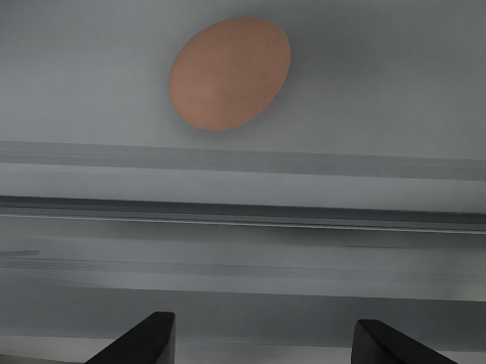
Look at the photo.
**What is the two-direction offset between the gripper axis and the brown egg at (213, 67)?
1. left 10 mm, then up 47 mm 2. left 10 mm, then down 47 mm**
1

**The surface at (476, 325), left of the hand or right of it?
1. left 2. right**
2

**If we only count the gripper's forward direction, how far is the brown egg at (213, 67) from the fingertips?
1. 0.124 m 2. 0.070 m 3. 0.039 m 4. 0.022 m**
1

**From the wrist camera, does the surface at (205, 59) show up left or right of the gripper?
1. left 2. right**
1

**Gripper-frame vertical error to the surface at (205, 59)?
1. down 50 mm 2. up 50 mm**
2

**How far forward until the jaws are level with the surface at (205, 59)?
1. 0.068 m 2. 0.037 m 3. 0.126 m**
3

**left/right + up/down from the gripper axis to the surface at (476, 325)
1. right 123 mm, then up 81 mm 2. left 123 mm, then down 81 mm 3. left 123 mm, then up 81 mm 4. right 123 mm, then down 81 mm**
4

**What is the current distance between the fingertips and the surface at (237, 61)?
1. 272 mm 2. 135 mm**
2

